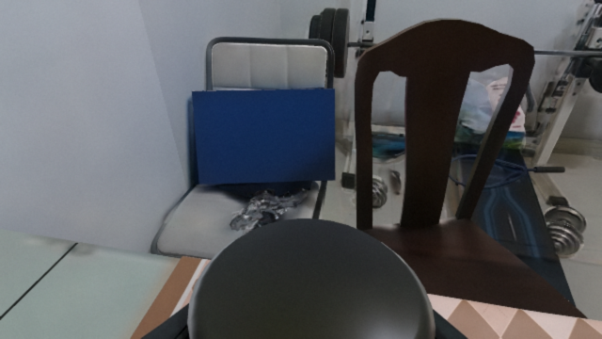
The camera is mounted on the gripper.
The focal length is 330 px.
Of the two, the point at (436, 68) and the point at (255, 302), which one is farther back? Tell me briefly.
The point at (436, 68), I'd say.
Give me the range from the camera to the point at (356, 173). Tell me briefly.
Somewhere near 0.87 metres.
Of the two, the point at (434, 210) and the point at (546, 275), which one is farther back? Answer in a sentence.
The point at (546, 275) is the farther one.
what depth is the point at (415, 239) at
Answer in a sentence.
The camera is 0.91 metres from the point at (415, 239).
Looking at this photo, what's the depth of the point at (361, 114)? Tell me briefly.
Somewhere near 0.78 metres.
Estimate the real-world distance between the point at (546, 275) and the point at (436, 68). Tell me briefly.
Somewhere around 0.94 metres.
